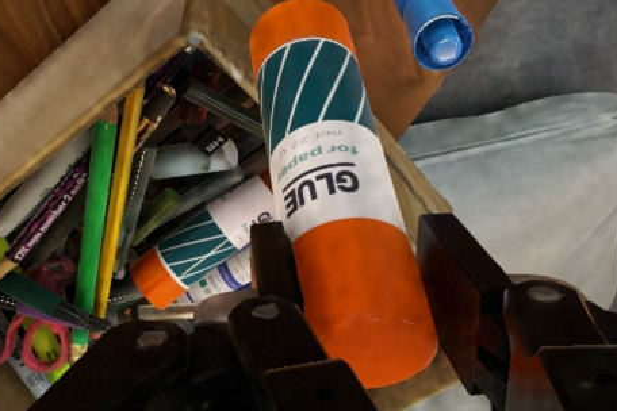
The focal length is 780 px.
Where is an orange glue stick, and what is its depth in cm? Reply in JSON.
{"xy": [310, 58], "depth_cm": 19.1}
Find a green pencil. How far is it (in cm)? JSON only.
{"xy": [108, 134], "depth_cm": 30.8}
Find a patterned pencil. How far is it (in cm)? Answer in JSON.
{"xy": [61, 202], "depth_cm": 34.6}
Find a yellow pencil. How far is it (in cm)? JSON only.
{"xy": [123, 166], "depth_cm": 32.2}
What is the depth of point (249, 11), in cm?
29.1
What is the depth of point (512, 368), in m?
0.118
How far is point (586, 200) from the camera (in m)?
0.775
